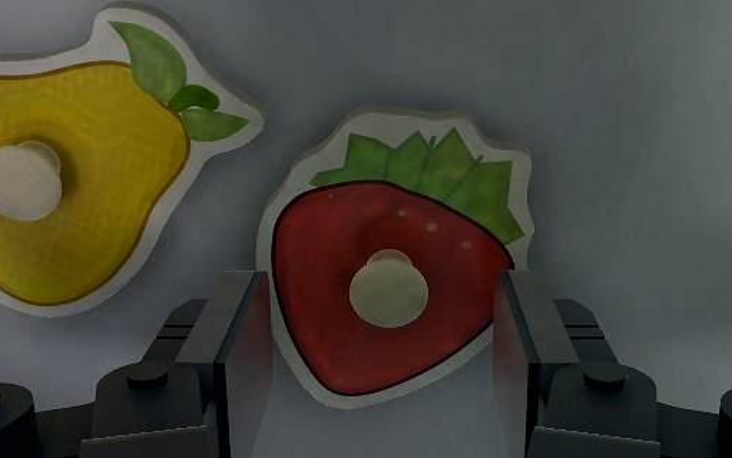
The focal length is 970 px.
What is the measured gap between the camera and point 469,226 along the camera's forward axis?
162 mm

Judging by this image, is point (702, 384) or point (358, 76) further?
point (702, 384)

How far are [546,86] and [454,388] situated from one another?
0.063 meters

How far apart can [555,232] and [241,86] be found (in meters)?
0.059

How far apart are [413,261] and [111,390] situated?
6.5 centimetres

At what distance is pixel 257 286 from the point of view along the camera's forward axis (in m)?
0.149

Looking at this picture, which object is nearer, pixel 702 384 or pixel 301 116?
pixel 301 116

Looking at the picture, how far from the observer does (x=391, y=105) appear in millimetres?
156

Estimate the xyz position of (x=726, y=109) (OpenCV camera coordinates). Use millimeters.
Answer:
(58, -19, 154)

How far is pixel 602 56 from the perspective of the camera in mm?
150

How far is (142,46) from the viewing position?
0.148 m

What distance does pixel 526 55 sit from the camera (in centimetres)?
15.1

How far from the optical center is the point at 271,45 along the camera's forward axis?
151mm

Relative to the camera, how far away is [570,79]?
0.500 feet

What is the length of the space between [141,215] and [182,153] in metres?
0.014

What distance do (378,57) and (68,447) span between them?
0.246 ft

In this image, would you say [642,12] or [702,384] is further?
[702,384]

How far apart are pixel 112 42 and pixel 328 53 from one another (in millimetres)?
33

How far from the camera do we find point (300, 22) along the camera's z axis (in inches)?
5.88

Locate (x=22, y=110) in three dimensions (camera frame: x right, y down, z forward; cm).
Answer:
(-5.5, -1.9, 15.4)

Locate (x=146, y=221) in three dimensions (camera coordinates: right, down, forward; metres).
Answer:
(-0.037, -0.001, 0.164)
